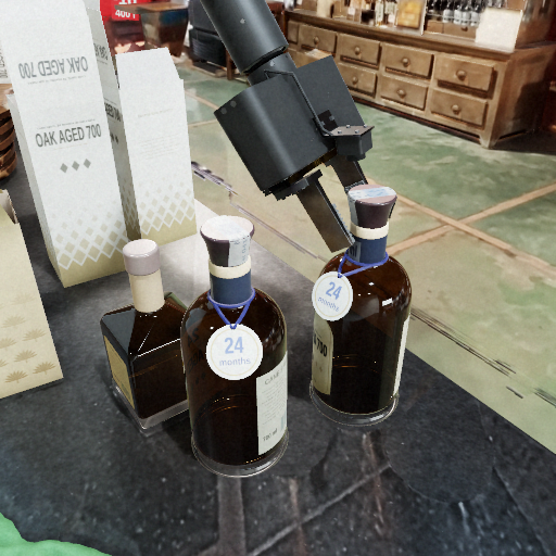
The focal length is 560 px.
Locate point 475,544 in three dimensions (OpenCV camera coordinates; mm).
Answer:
(165, 223, 465)

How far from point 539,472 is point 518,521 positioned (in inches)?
2.50

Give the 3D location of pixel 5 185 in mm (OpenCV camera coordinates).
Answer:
(-545, -186, 1112)

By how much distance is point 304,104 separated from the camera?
46.4 cm

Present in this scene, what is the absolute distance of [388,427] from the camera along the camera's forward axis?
57.4 cm

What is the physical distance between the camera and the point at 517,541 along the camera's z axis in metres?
0.467

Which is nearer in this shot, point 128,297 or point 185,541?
point 185,541

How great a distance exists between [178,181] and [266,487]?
20.23 inches

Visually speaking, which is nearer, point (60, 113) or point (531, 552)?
point (531, 552)

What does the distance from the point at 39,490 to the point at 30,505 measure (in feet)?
0.052

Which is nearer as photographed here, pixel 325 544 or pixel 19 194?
pixel 325 544

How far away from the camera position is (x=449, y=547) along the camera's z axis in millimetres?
463

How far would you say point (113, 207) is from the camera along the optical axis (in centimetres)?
78.0

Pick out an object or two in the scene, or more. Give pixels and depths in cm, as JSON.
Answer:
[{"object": "gift box", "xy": [62, 138], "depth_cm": 70.1}, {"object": "round bottle", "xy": [375, 324], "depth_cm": 50.2}]

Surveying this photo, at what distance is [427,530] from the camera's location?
47.6 centimetres

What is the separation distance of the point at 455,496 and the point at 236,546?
7.94 inches

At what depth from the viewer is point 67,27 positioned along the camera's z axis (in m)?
0.651

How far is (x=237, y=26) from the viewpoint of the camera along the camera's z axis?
0.451 m
